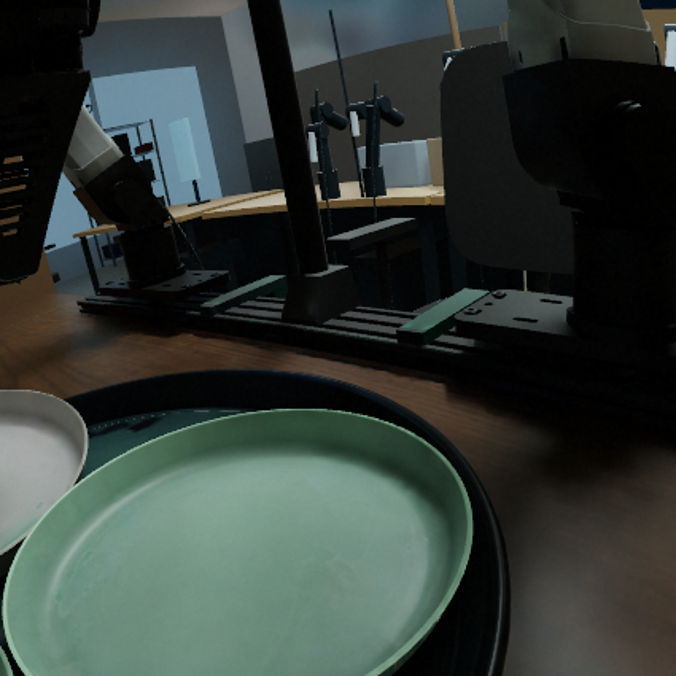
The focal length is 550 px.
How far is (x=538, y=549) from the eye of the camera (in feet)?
0.636

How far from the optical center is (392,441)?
0.248 metres

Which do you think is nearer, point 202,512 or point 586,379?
point 202,512

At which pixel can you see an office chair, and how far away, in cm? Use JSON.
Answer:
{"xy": [365, 233], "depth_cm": 121.6}

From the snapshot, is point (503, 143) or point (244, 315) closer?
point (244, 315)

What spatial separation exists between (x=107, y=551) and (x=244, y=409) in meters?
0.139

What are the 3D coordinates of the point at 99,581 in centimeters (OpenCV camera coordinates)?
(-9.9, 9.8, 19.7)

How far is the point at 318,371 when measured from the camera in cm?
39.1

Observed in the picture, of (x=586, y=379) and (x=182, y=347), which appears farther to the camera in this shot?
(x=182, y=347)

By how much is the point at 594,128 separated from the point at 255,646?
0.243 metres

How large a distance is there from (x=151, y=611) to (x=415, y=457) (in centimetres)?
12.7

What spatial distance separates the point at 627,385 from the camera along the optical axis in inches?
10.62

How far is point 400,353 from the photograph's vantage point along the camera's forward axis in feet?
1.239

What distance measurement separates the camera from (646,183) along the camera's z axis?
0.690 ft

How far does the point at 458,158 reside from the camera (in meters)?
1.321

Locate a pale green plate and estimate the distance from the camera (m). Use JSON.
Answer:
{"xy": [169, 560], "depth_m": 0.206}

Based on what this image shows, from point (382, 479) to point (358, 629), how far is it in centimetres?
8.8

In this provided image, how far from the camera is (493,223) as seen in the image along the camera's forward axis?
1296mm

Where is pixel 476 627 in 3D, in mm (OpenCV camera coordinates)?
(43, 84, 145)
